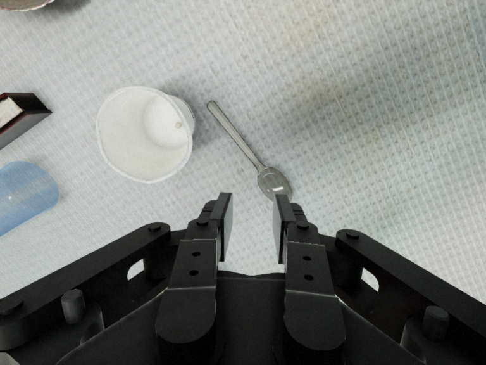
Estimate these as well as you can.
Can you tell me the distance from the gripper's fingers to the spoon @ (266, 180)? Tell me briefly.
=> Estimated at 0.148 metres.
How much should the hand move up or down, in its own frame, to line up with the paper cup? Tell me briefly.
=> 0.032 metres up in the tool frame.
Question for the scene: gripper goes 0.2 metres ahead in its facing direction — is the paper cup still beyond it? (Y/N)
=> N
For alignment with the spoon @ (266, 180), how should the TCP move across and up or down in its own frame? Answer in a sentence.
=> You'd move 0.014 metres right and 0.027 metres down.
